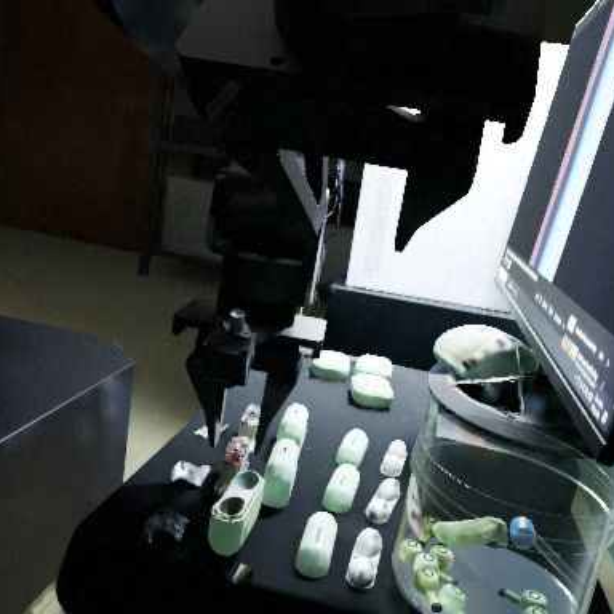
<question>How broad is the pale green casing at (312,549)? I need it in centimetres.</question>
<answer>2.0</answer>
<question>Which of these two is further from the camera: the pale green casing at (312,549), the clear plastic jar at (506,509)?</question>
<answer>pale green casing</answer>
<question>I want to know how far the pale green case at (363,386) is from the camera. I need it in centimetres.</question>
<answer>64.6</answer>
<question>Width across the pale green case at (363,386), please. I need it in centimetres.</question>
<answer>4.2</answer>
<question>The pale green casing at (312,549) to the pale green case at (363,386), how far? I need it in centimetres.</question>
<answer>28.7</answer>
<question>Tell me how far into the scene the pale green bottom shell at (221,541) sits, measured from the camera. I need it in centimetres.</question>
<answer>35.5</answer>
